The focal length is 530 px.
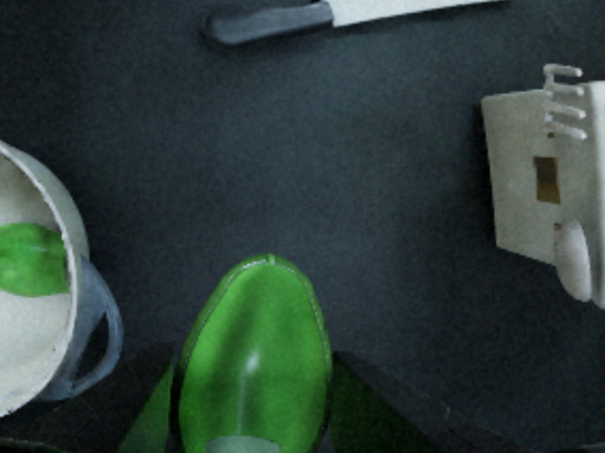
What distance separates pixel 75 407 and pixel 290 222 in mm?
175

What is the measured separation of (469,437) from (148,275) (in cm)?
18.2

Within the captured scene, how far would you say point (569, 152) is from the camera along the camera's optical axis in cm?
17.2

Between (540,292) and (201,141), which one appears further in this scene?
(540,292)

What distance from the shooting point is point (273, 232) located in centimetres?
23.6

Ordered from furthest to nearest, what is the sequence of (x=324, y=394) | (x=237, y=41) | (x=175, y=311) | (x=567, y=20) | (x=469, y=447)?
(x=567, y=20), (x=175, y=311), (x=237, y=41), (x=324, y=394), (x=469, y=447)

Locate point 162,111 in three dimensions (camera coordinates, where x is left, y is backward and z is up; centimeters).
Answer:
(5.9, -21.9, 5.1)

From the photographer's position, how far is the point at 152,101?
218 mm

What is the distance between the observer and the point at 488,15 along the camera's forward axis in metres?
0.24

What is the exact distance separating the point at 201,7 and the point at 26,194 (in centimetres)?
11.4

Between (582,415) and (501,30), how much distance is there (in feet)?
0.76

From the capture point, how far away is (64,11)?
0.20 meters

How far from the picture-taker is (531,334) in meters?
0.27

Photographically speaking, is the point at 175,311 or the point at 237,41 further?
the point at 175,311

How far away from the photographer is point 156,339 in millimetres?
232

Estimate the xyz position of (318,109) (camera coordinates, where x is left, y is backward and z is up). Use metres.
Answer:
(-0.008, -0.233, 0.052)

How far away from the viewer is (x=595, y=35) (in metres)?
0.26

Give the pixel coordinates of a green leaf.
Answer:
[256,339]
